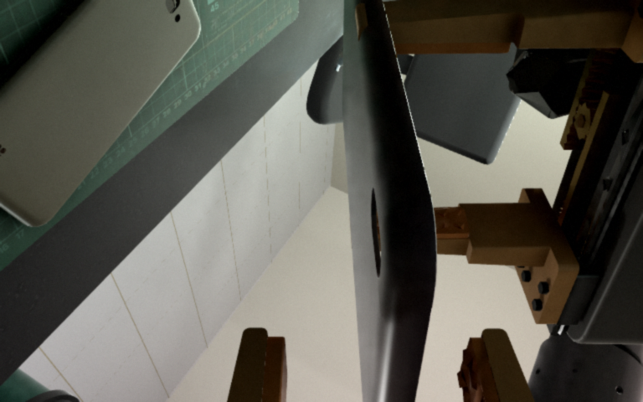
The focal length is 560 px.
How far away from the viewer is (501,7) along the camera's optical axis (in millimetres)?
127

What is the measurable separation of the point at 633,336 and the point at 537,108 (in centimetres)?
7.9

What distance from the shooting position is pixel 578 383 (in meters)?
0.466

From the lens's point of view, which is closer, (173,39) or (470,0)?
(470,0)

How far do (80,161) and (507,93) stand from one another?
1.482 m

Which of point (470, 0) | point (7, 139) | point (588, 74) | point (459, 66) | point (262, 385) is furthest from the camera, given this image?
point (459, 66)

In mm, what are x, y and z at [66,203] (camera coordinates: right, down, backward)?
(-136, 1, -298)

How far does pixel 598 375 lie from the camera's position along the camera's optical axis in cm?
46.8

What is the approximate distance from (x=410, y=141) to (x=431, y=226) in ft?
0.061

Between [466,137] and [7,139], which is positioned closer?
[7,139]

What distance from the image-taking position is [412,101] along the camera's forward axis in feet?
5.541

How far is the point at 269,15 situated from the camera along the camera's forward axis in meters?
0.404

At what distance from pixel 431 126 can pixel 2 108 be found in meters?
1.534

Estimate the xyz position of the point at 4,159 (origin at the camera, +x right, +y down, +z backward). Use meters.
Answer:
(-0.135, -0.018, -0.239)

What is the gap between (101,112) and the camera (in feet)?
0.916

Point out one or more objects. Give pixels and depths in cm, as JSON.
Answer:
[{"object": "black phone back cover", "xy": [399, 186], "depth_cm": 8.1}]

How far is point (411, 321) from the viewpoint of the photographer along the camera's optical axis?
8.1 cm

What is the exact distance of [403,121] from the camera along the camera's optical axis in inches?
3.68
